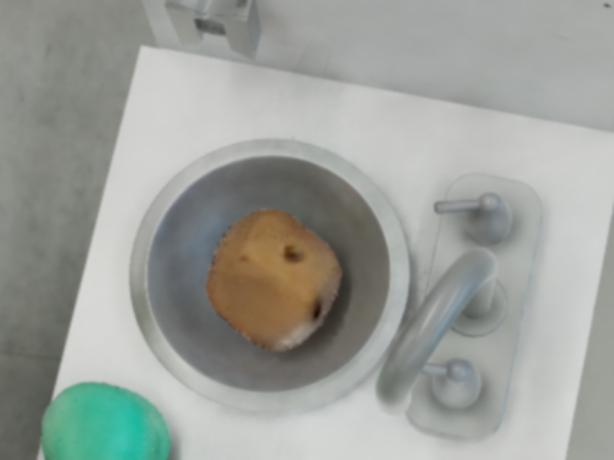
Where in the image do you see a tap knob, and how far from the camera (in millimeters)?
[457,387], 1214 millimeters

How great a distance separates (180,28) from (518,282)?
246 millimetres

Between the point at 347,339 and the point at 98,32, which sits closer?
the point at 347,339

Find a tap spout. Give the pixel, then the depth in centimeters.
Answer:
(469, 281), 111.8 centimeters

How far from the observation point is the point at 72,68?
5.923 ft

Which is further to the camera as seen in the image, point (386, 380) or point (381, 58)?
point (381, 58)

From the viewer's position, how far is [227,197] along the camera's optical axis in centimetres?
131.8

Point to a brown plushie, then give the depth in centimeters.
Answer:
(283, 278), 127.1 centimeters

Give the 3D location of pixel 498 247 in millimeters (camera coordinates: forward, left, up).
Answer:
(1269, -112, -11)

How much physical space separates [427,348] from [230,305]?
0.665 ft

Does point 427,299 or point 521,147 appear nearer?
point 427,299

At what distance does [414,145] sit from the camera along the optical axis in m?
1.303

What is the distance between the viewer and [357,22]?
120.3 cm

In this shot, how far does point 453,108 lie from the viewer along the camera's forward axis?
1.308 m

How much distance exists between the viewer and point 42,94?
5.908ft

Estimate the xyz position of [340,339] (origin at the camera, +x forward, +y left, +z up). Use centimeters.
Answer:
(130.6, -2.0, -6.6)

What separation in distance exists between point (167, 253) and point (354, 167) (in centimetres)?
12.4

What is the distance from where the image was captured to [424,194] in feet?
4.251

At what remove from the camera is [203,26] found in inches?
47.83

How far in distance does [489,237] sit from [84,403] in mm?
251
